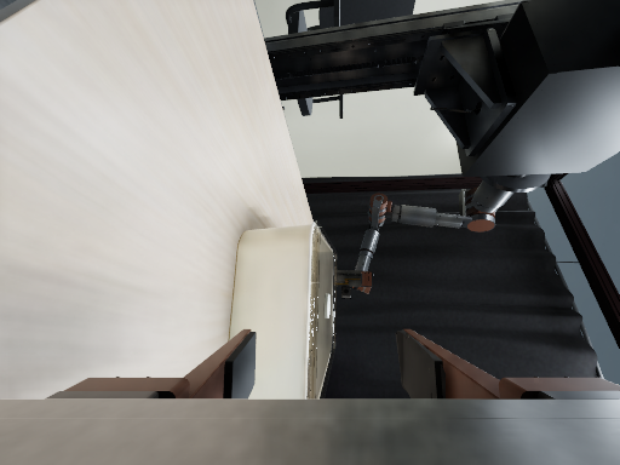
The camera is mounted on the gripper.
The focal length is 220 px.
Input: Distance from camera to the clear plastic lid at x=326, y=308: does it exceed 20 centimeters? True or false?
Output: true
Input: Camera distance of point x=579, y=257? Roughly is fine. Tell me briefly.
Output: 129 centimeters or so.
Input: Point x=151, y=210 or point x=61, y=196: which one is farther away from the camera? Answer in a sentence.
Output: Point x=151, y=210 is farther.
